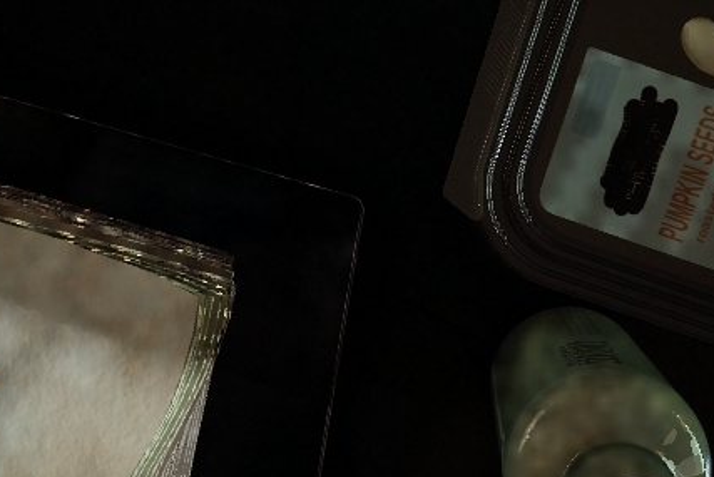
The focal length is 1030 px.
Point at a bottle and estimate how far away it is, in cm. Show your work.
Location: (572, 364)
Edge pixels: (500, 462), (677, 390)
Apparent span = sqrt((677 - 500)**2 + (462 - 390)**2) = 191 px
Real span ~ 4.3 cm
Depth = focal length * real span / apparent span = 1030 * 4.3 / 191 = 23.2 cm
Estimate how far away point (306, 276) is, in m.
0.292
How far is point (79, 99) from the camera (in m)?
0.325
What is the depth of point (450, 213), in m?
0.327
